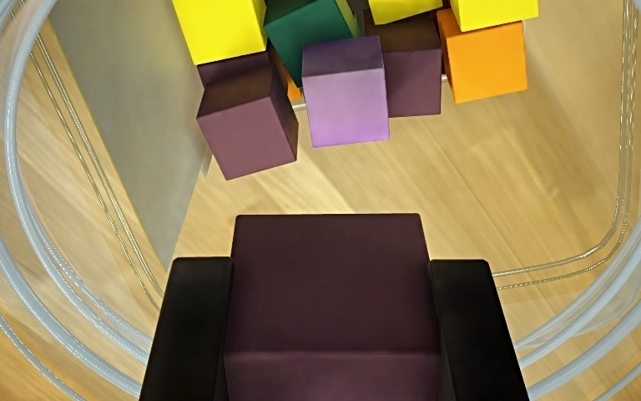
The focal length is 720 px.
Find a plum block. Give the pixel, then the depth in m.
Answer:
[234,124], 0.227 m

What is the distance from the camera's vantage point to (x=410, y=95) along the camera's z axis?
0.817 feet

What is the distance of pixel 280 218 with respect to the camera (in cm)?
9.7

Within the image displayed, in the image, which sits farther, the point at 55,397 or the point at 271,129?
the point at 55,397

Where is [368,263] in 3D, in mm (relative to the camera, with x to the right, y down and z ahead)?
(6, 8, 89)

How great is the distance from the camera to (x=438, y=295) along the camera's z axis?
3.20 inches

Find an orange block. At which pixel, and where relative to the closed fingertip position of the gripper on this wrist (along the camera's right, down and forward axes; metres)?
(480,69), offset (0.053, -0.059, 0.151)

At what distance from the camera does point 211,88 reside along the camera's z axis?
0.240 m

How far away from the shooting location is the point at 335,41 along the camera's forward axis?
0.774 feet

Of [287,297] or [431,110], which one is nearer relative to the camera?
[287,297]

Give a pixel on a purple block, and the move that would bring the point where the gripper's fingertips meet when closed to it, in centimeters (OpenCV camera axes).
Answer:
[333, 94], offset (0.3, -4.7, 12.8)

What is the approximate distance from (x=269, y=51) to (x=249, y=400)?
0.176m

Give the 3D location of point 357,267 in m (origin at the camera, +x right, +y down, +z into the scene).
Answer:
(0.005, 0.008, 0.089)

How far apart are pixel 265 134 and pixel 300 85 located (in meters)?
0.028

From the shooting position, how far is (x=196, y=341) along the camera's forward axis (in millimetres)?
75

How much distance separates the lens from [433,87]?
0.810 ft

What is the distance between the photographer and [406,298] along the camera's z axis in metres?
0.084

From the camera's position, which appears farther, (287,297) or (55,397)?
(55,397)

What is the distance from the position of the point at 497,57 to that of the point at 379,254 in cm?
16.8
